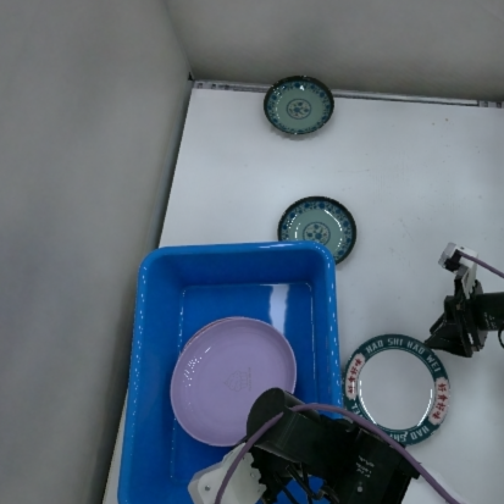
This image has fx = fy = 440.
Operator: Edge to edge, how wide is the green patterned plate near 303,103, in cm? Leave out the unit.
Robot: 15.0
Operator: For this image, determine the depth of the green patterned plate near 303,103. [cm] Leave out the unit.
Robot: 95.4
